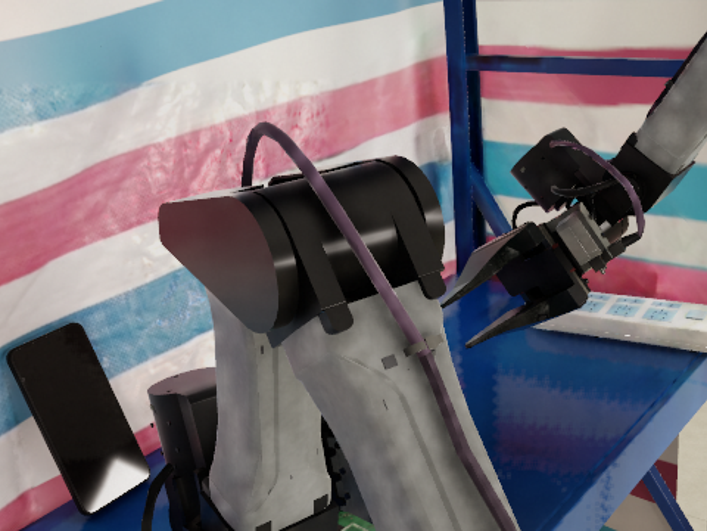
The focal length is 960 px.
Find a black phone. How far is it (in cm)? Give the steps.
Pixel: (97, 471)
Opposite edges: (40, 336), (118, 498)
Span in the image = √((118 - 40)² + (498 - 336)²) = 180 px
True span ≈ 16.4 cm
Distance from the camera = focal length · true span / span in the image = 960 · 16.4 / 180 = 87.5 cm
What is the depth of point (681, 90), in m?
0.88
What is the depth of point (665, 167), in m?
0.91
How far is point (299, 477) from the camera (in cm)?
56.3
